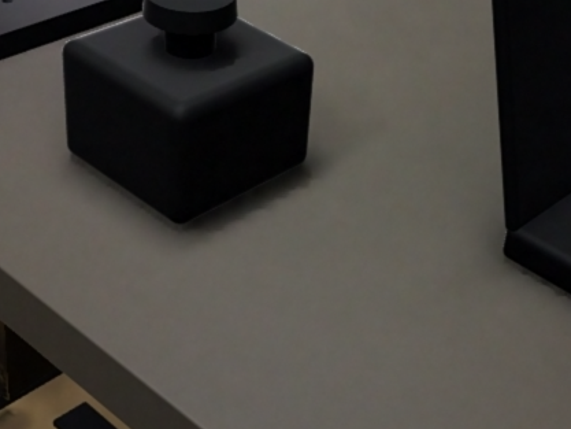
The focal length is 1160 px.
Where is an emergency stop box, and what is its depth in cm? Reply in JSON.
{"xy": [169, 95], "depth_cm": 46.5}
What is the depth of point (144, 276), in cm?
46.1
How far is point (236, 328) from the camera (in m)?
0.441
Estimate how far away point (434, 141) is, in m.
0.567
